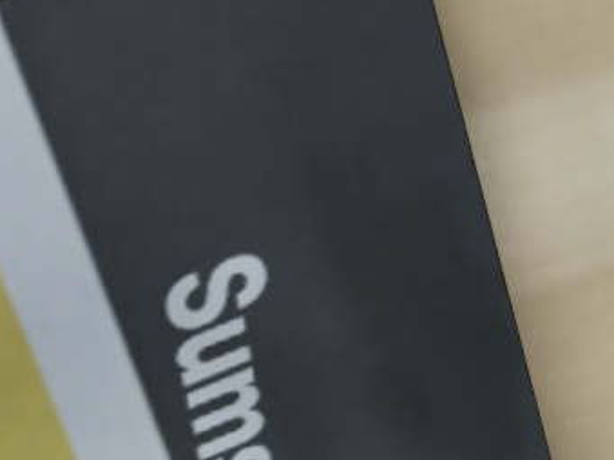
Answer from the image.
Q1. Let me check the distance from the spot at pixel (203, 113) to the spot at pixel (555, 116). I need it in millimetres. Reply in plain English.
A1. I'd say 50 mm.

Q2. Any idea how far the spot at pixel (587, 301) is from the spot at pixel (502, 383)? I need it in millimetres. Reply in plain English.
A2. They're about 21 mm apart.

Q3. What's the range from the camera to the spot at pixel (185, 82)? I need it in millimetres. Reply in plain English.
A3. That's 113 mm.

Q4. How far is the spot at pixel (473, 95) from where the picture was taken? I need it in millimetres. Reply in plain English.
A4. Estimated at 133 mm.

